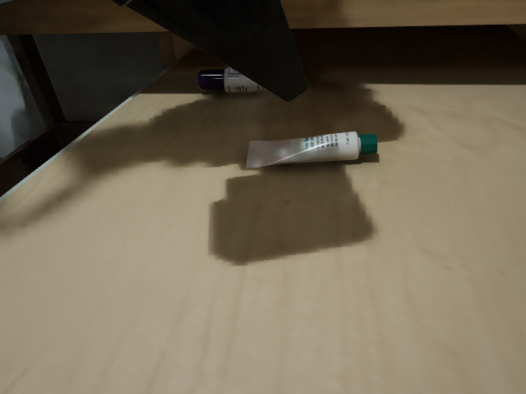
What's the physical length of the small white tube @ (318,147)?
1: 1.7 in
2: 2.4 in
2
